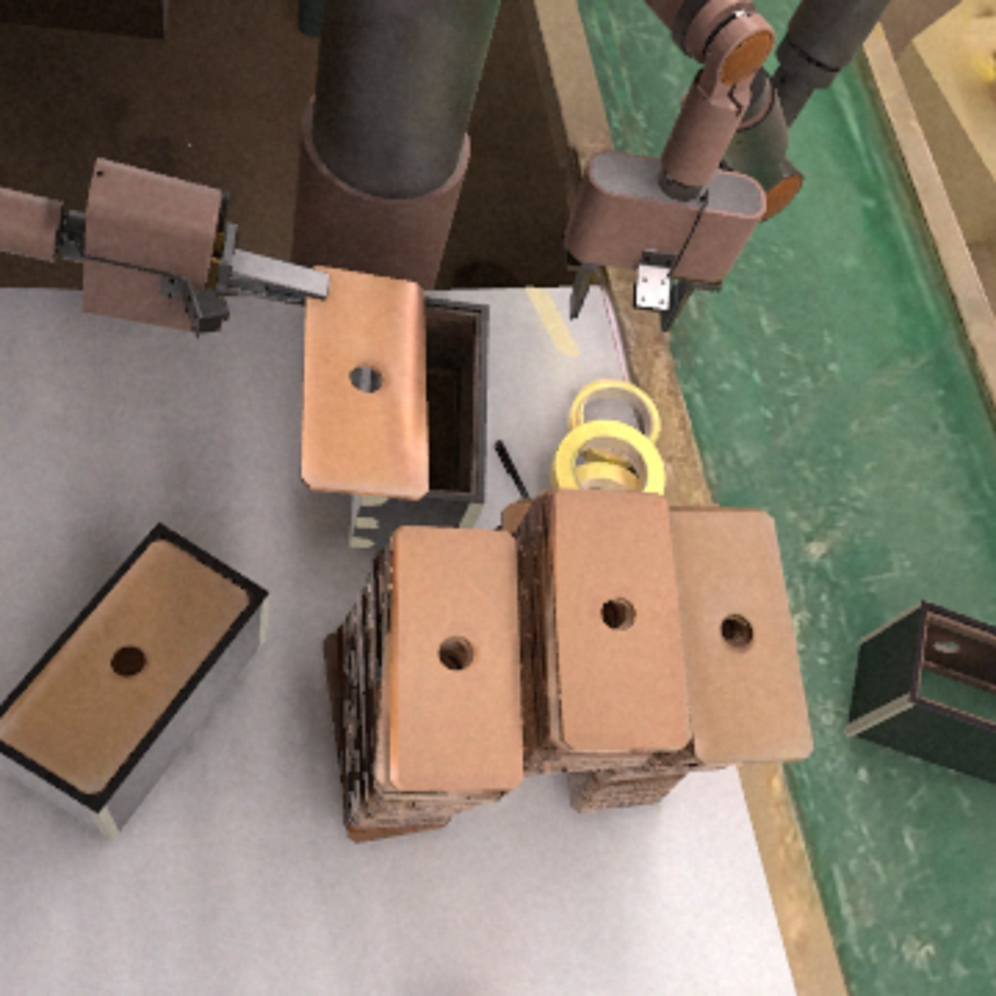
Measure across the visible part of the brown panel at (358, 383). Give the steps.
True span ≈ 9.3 cm
Opposite edges: (302, 383), (425, 383)
Span in pixels = 425 - 302 = 123 px
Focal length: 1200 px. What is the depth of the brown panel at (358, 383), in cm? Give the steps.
Depth = focal length * true span / span in pixels = 1200 * 9.3 / 123 = 90.7 cm
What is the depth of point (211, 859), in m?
1.022
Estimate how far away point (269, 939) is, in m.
1.011
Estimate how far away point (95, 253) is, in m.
0.847
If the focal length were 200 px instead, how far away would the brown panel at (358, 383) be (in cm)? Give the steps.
Depth = focal length * true span / span in pixels = 200 * 9.3 / 123 = 15.1 cm
